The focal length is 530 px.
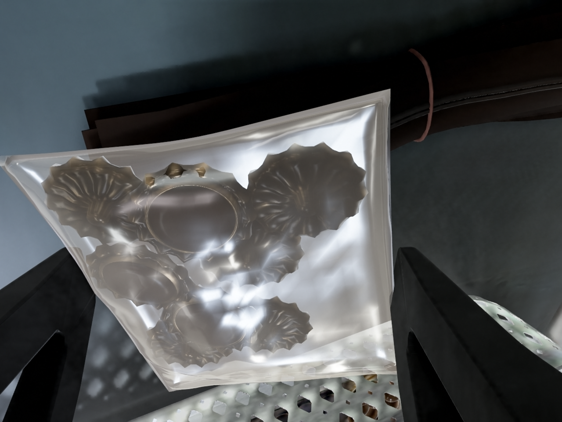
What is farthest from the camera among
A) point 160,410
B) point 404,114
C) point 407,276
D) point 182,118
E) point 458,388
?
point 160,410

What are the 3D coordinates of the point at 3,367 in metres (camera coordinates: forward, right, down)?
(0.070, -0.037, 0.021)

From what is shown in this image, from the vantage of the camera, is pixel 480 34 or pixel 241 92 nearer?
pixel 241 92

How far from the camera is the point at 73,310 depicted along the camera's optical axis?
0.092 m

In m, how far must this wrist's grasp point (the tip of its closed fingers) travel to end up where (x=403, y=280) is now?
0.030

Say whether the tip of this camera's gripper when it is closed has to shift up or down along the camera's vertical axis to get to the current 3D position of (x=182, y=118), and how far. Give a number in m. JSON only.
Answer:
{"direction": "up", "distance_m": 0.038}

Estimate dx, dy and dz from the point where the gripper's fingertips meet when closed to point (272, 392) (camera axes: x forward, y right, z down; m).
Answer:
(0.153, 0.004, 0.076)

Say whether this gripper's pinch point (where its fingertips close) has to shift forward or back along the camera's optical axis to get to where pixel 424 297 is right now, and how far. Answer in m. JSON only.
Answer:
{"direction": "back", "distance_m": 0.022}

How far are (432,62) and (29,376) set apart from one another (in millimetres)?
151

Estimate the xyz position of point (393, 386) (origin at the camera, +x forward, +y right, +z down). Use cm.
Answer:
(25.0, 5.3, 8.3)

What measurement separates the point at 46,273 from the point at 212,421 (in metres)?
0.181

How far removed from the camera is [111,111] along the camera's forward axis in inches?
5.97

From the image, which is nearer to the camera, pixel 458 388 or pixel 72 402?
pixel 458 388

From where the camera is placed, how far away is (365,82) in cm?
17.1

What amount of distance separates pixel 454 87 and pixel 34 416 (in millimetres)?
158

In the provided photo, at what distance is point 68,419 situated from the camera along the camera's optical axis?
0.090m

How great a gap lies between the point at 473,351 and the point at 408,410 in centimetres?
3.2

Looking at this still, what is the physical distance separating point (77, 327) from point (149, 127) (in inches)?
2.92

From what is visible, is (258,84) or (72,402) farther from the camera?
(258,84)

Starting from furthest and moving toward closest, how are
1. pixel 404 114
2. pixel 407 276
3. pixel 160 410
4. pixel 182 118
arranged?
pixel 160 410, pixel 404 114, pixel 182 118, pixel 407 276

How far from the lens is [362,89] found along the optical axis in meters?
0.169

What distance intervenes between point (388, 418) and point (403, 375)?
16.0cm

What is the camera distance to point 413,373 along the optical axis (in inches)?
3.41

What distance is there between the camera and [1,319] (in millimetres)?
69

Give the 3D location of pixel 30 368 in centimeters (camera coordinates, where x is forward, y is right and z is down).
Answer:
(8.7, -4.1, 2.6)

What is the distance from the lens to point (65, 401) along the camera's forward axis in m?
0.089

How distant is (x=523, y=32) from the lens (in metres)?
0.184
